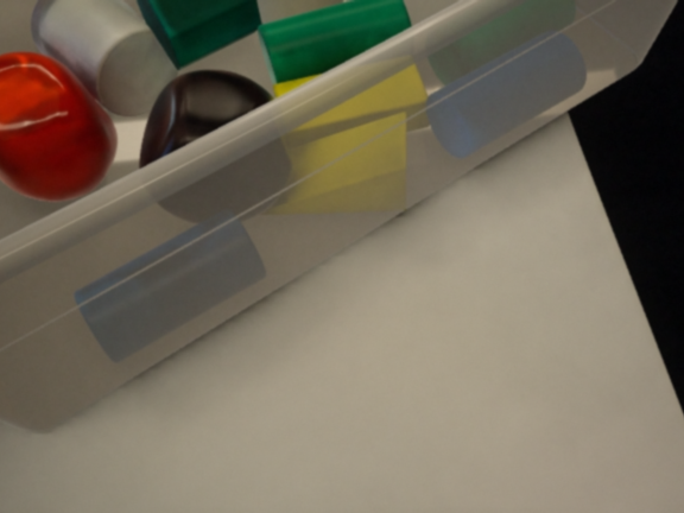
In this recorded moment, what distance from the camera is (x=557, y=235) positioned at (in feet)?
0.992

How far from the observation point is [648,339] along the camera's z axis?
0.907 feet

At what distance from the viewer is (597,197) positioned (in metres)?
0.310

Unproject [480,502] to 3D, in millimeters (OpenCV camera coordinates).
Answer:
(45, 80, 252)

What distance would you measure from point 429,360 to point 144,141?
13.4 cm

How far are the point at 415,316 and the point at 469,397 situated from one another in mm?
37

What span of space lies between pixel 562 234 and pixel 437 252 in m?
0.049

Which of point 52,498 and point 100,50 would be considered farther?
point 100,50

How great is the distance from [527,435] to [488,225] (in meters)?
0.086

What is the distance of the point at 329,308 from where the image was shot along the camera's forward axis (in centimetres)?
29.5

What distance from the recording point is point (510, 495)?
25.3 cm

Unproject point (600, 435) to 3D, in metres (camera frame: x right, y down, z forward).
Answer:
(0.087, 0.060, 0.260)

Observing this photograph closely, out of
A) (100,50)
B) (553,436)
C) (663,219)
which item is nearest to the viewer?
(553,436)

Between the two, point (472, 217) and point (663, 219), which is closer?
point (472, 217)

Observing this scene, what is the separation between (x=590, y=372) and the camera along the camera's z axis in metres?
0.272

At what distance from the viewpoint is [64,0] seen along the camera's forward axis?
1.085 feet

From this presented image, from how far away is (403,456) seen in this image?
0.263 meters

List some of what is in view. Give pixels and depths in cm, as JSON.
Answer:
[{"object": "red toy", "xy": [18, 105], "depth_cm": 29.0}]
